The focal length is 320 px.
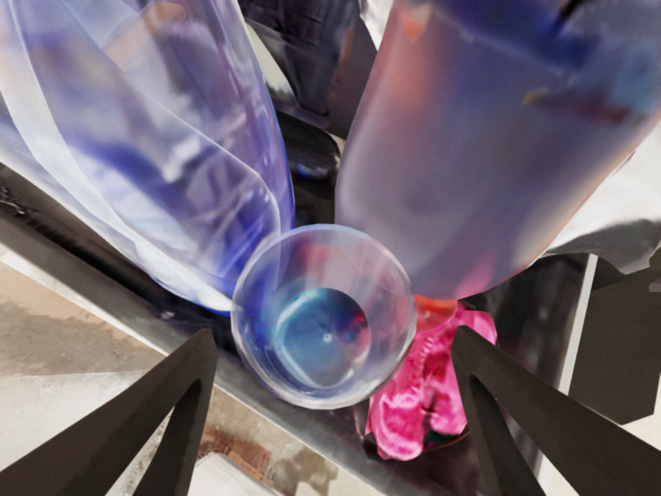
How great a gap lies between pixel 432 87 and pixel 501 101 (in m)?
0.015

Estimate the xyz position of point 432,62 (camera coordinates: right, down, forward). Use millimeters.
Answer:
(21, -39, 67)

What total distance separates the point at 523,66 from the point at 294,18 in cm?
17.1

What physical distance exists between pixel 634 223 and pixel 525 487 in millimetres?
140

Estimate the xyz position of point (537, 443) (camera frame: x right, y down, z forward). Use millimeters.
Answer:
(44, 41, 68)

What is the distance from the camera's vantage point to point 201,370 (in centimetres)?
9.8

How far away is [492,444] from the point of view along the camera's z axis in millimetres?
88

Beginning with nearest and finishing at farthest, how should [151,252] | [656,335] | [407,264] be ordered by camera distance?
[151,252] → [407,264] → [656,335]

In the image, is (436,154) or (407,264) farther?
(407,264)

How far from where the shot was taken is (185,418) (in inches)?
3.65

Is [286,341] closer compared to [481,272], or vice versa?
[481,272]

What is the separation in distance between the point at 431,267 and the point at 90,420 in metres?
0.116

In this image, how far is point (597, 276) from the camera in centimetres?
72.1

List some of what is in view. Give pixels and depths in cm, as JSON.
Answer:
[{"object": "translucent cup", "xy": [303, 288], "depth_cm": 18.5}]

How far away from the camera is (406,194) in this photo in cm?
10.7

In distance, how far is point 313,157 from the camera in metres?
0.191

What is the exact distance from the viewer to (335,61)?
19.7 cm

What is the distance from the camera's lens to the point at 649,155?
0.449ft
